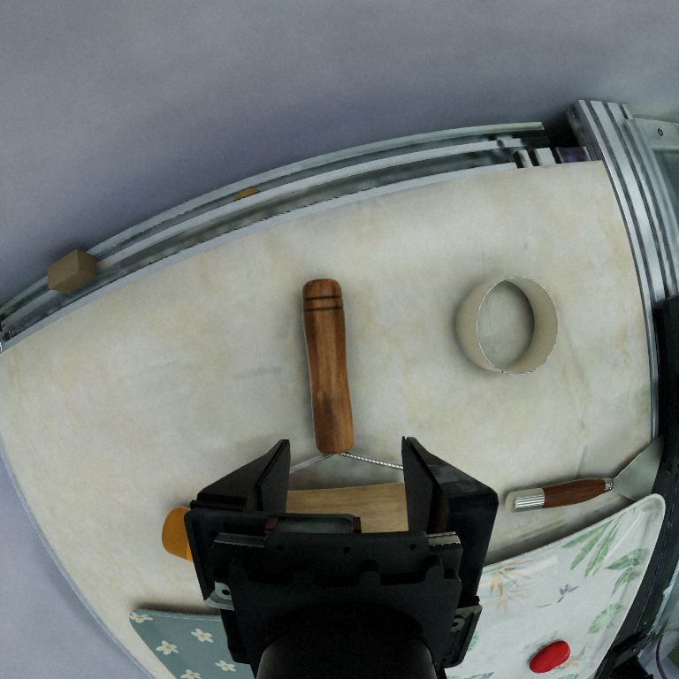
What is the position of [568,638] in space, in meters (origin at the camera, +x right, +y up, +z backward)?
(0.323, -0.421, -0.271)

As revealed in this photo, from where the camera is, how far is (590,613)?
26.7cm

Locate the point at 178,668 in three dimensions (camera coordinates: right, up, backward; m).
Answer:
(-0.211, -0.430, -0.263)

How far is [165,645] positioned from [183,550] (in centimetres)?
24.4

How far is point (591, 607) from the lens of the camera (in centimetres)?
26.6

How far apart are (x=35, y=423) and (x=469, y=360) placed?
1.365 feet

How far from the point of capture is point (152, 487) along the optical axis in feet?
0.826

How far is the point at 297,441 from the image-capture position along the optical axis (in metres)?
0.248

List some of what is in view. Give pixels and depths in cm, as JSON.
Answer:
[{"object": "metal ring cutter", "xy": [537, 299], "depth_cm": 22.5}, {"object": "small brown block", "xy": [82, 264], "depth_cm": 26.1}, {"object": "red dough", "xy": [553, 652], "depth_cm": 25.3}, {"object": "scraper", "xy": [642, 483], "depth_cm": 25.1}, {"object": "wooden dough roller", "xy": [339, 424], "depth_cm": 21.6}]

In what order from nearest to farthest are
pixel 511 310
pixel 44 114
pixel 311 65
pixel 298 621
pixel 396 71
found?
pixel 298 621, pixel 44 114, pixel 311 65, pixel 396 71, pixel 511 310

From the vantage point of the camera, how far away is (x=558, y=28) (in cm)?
12.4

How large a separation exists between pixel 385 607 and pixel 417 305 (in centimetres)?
19.5

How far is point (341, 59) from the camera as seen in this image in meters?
0.155

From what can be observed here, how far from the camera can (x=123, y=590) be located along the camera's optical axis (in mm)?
263

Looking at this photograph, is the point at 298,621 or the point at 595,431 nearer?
the point at 298,621

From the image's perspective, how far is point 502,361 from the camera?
24.4 centimetres

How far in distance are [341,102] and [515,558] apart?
40.0 centimetres

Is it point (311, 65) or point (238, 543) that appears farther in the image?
point (311, 65)
